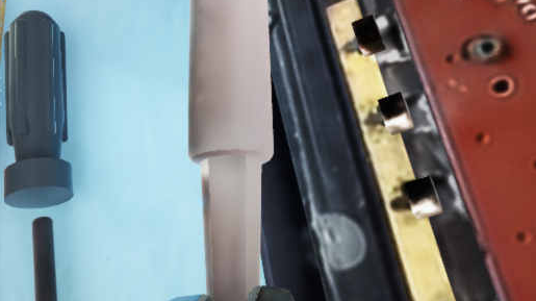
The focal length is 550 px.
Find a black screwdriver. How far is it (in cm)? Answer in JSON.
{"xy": [47, 80], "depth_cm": 19.5}
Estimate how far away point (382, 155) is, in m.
0.142
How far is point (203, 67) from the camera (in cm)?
8.0
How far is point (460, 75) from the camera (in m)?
0.135
